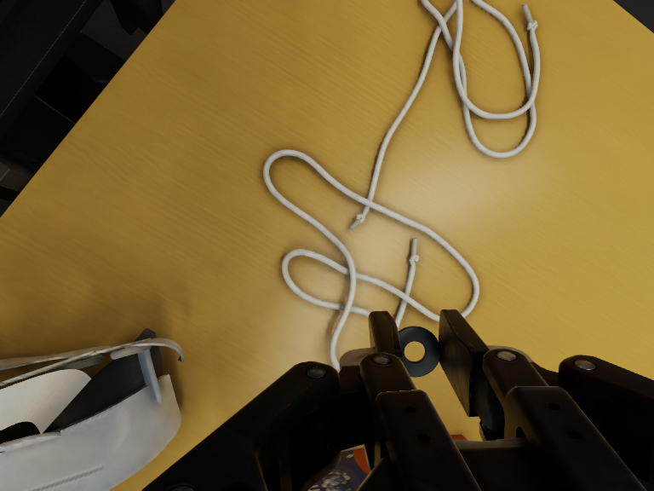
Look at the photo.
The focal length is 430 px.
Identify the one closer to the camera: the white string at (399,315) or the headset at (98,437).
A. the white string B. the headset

B. the headset

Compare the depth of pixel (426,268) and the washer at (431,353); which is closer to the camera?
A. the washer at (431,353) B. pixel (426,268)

A. the washer at (431,353)

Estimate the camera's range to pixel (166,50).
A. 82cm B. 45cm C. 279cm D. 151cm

B. 45cm

